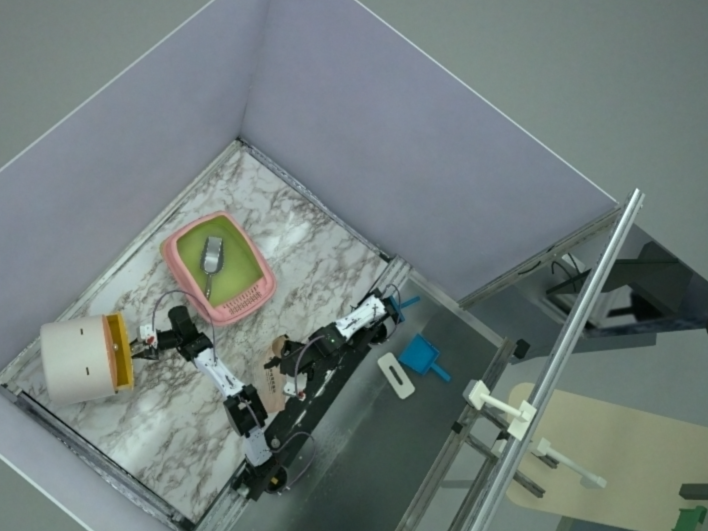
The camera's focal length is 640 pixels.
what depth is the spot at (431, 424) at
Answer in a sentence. The depth of the spot at (431, 424) is 2.26 m.
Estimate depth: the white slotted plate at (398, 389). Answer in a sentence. Seen from the camera, the white slotted plate at (398, 389) lies at a depth of 2.26 m.
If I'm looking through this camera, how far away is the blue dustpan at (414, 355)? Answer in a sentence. The image puts the blue dustpan at (414, 355) at a depth of 2.32 m.
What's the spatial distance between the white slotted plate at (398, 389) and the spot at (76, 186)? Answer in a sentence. The distance separating the white slotted plate at (398, 389) and the spot at (76, 186) is roughly 1.27 m.
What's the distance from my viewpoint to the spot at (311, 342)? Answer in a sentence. The spot at (311, 342) appears at a camera distance of 1.68 m.
